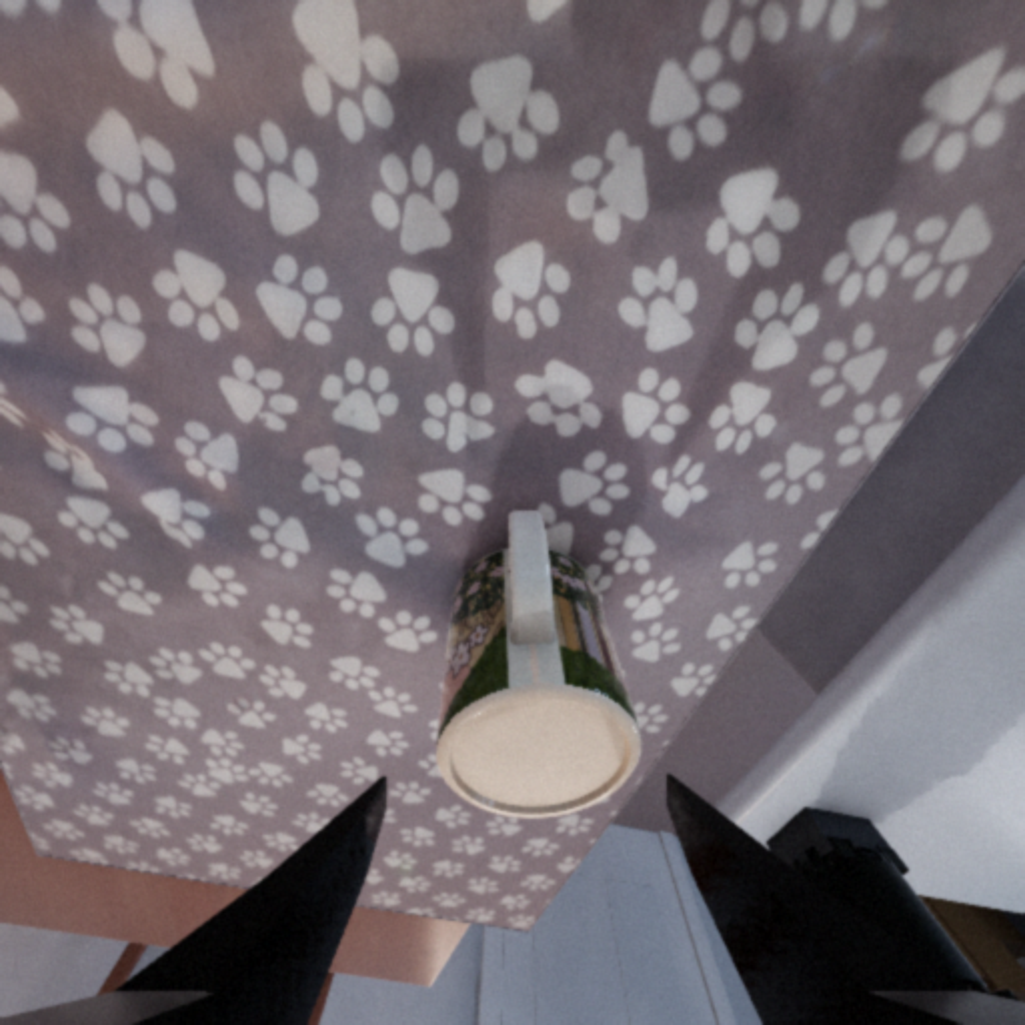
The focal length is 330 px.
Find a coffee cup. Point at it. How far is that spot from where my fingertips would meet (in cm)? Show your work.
Where the fingertips would meet: pixel (526, 791), depth ≈ 10.6 cm
Coffee cup: pixel (531, 733), depth ≈ 11.0 cm
Ahead = object depth - fingertip depth = 11.0 - 10.6 = 0.4 cm
Right of the fingertips ≈ 0.2 cm
Down from the fingertips ≈ -1.6 cm
Straight-line distance = √(ahead² + right² + down²) = √(0.4² + 0.2² + (-1.6)²) = 1.7 cm
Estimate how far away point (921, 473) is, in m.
0.255
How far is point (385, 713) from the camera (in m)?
0.226
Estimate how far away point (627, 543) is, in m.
0.172
